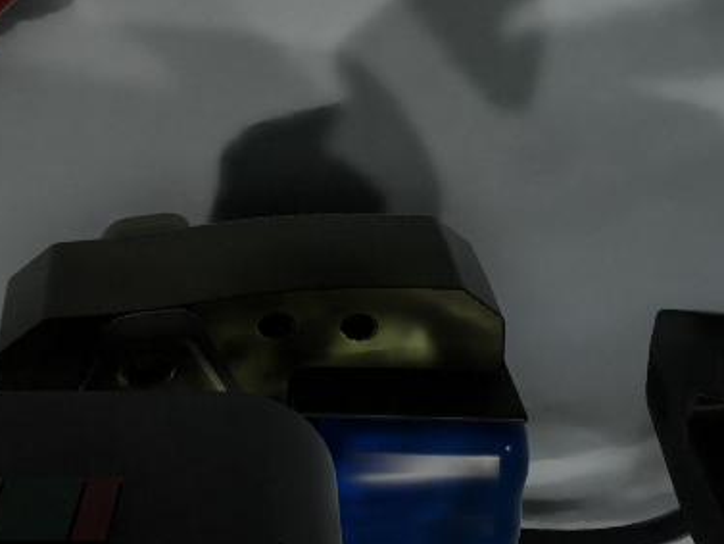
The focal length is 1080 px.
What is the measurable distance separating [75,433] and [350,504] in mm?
100

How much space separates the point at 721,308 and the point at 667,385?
1.98 inches

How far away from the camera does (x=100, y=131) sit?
0.169m

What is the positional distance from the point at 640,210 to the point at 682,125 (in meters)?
0.015

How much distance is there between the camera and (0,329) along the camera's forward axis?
0.145 metres

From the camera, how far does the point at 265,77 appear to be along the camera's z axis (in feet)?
0.537

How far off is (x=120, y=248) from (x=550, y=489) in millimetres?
97

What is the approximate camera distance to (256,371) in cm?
14.8

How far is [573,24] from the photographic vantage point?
15.8cm

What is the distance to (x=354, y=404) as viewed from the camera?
146 mm

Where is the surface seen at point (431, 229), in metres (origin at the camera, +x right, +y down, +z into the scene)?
(0.010, -0.006, 0.158)

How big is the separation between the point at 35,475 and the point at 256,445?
0.011 metres

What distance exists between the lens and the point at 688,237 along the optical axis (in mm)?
176

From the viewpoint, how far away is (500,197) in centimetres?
17.3

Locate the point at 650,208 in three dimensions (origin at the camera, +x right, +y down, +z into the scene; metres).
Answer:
(0.045, -0.010, 0.173)

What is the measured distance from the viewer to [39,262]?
153 mm

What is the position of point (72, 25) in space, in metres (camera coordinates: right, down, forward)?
(-0.044, -0.038, 0.160)

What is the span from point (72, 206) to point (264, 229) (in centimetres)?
4.2
